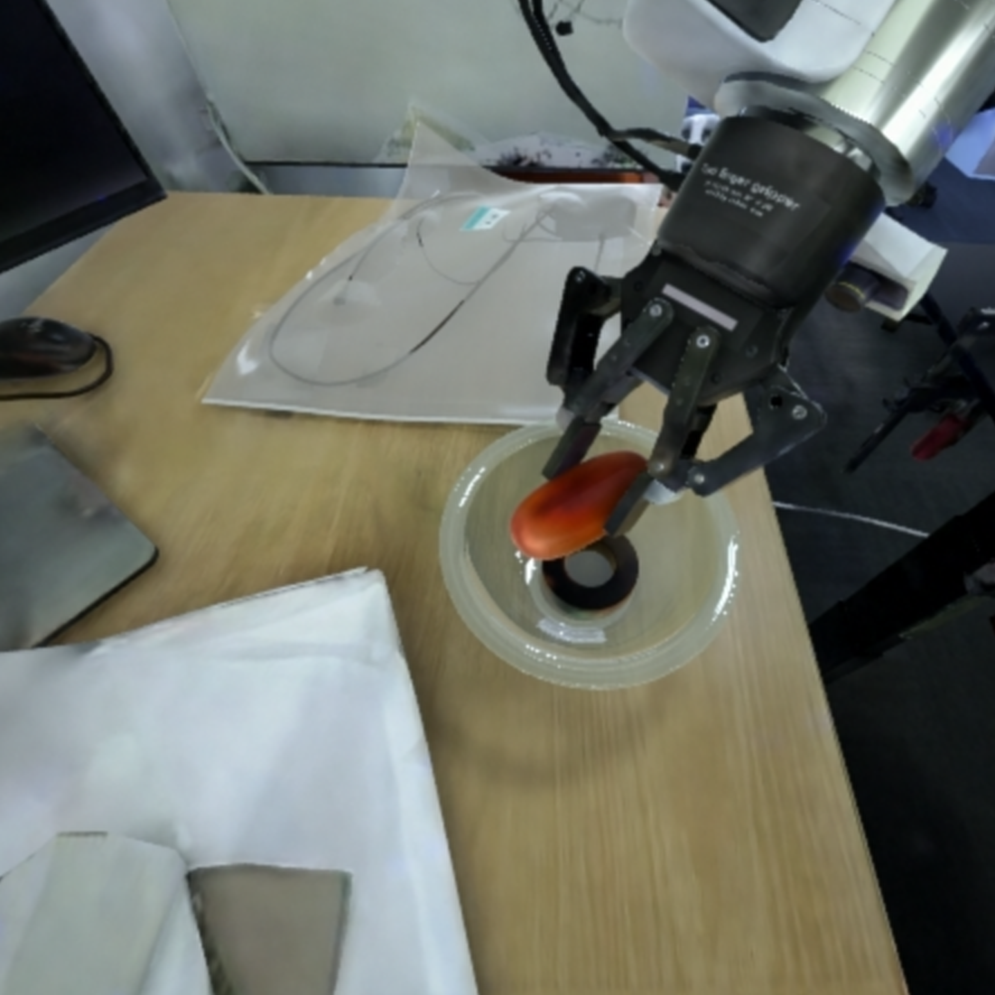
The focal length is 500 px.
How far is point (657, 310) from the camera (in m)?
0.219
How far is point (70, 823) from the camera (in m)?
0.227
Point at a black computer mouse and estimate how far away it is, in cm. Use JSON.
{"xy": [1, 352], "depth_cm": 43.7}
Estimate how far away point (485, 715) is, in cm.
30.4
